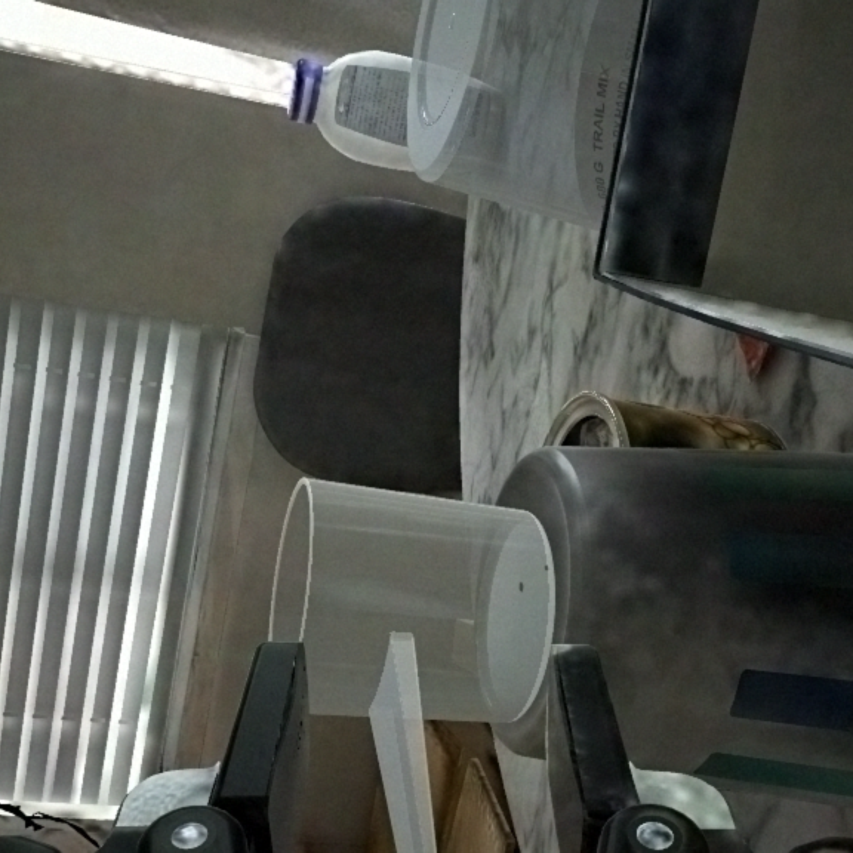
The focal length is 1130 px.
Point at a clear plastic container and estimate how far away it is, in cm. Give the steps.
Position in the image: (445, 610)
Endpoints: (385, 796), (429, 496)
Size in pixels = sqrt((429 - 385)**2 + (796 - 496)**2) = 303 px
Physical size ~ 5.7 cm
Depth = focal length * physical size / size in pixels = 1130 * 5.7 / 303 = 21.3 cm
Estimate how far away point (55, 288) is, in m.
1.696
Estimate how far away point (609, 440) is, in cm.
38.8
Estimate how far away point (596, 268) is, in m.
0.236
